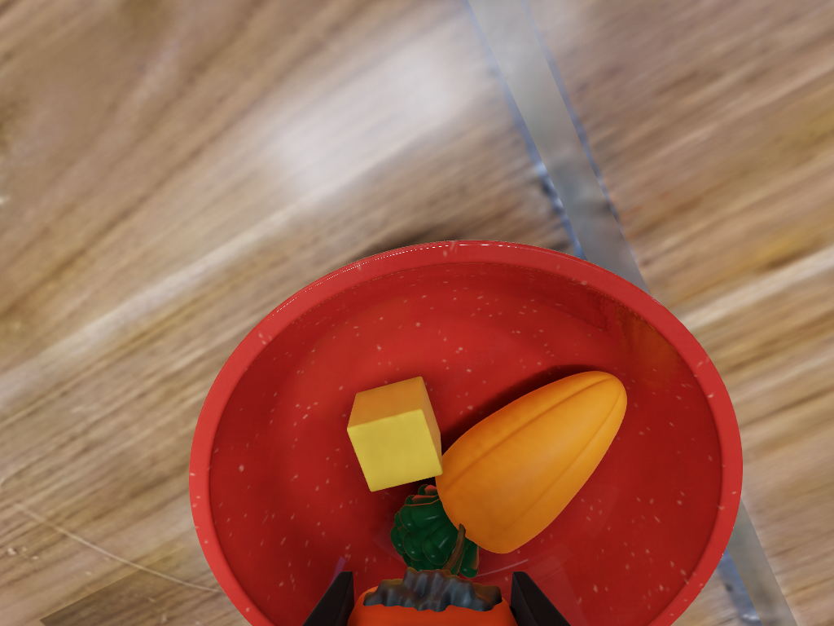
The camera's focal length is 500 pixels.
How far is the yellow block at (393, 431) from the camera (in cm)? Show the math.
Actual span ~ 3.6 cm
Opposite edges: (381, 386), (407, 483)
Span in the image = sqrt((407 - 381)**2 + (483 - 386)**2) = 100 px
Depth = focal length * actual span / span in the image = 500 * 3.6 / 100 = 18.0 cm
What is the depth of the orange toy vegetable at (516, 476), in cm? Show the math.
Actual span ~ 4.0 cm
Opposite edges: (469, 429), (556, 516)
Span in the image = sqrt((556 - 469)**2 + (516 - 429)**2) = 123 px
Depth = focal length * actual span / span in the image = 500 * 4.0 / 123 = 16.3 cm
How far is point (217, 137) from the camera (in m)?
0.170
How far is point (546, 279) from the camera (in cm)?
13.9
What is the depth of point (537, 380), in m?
0.192
